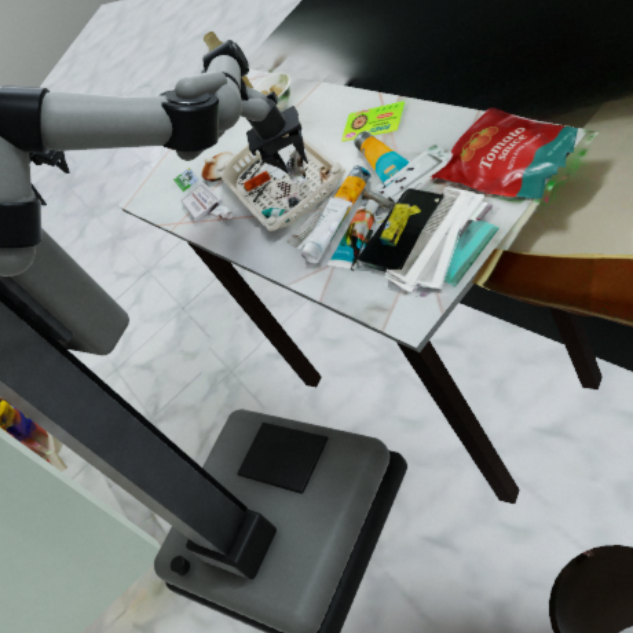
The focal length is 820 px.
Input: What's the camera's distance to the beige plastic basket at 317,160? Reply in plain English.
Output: The beige plastic basket at 317,160 lies at roughly 1.63 m from the camera.
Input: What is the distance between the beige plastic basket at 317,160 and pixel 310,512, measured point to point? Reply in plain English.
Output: The Euclidean distance from the beige plastic basket at 317,160 to pixel 310,512 measures 0.77 m.
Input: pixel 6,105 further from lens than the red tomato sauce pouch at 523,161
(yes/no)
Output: No.
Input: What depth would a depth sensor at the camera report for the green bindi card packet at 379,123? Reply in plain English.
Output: The z-distance from the camera to the green bindi card packet at 379,123 is 1.61 m.
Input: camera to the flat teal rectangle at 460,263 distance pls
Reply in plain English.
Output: In camera coordinates, the flat teal rectangle at 460,263 has a depth of 1.30 m.
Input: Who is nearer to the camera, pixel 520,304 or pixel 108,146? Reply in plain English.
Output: Of pixel 520,304 and pixel 108,146, the lower depth value goes to pixel 108,146.
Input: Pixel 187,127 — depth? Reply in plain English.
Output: In this image, the depth of pixel 187,127 is roughly 1.11 m.
